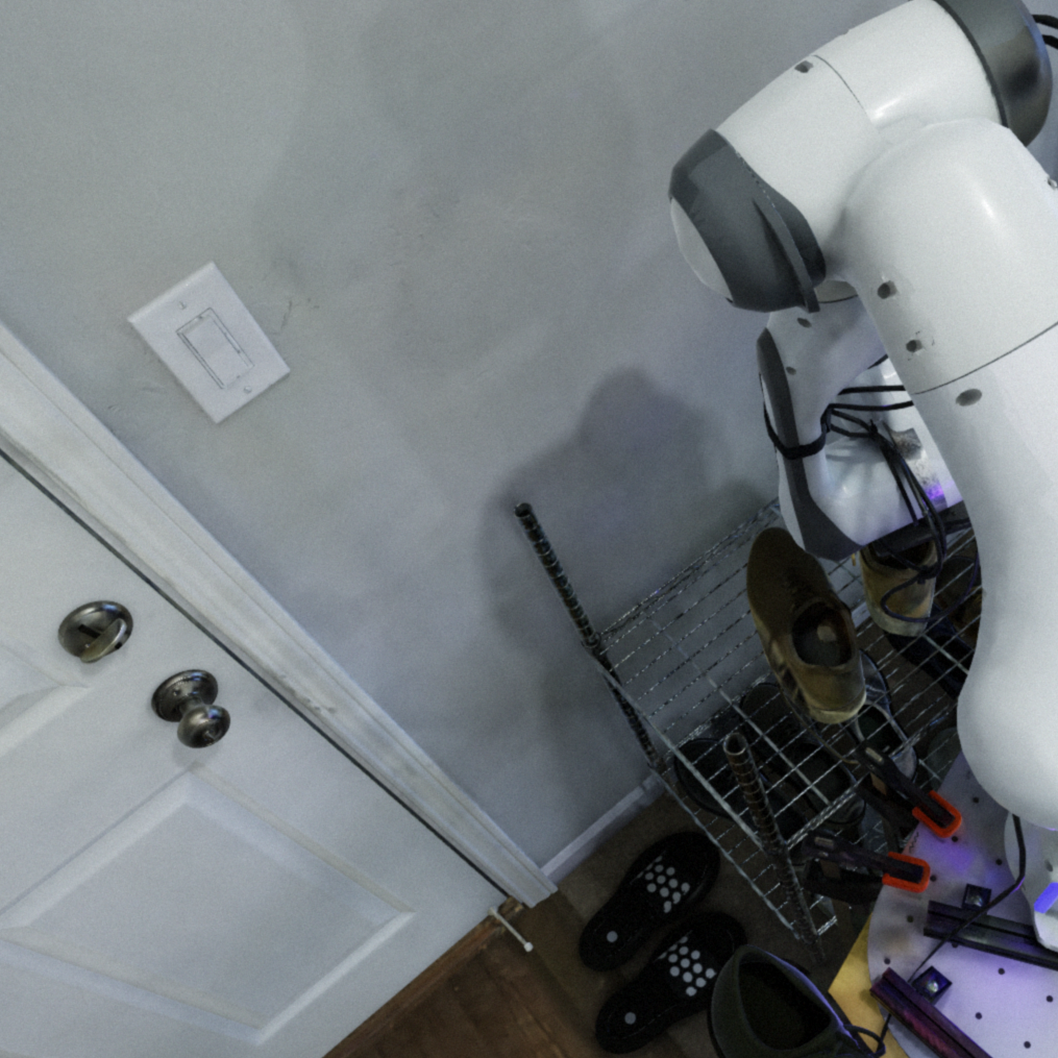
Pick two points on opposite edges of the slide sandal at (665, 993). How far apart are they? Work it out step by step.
True size ≈ 29.0 cm
Edge pixels: (612, 1053), (734, 918)
Size in the image = √((734 - 612)² + (1053 - 918)²) = 182 px
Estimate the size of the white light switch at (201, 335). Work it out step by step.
True size ≈ 12.0 cm
Edge pixels: (168, 288), (249, 402)
Size in the image = √((249 - 168)² + (402 - 288)²) = 140 px
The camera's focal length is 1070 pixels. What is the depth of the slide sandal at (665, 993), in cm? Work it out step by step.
Depth = focal length · true size / size in the image = 1070 · 29.0 / 182 = 170.5 cm
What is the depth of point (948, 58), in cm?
54.4
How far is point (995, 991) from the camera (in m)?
0.859
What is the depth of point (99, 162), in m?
0.746
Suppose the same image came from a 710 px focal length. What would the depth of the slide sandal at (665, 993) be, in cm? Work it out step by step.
Depth = focal length · true size / size in the image = 710 · 29.0 / 182 = 113.1 cm
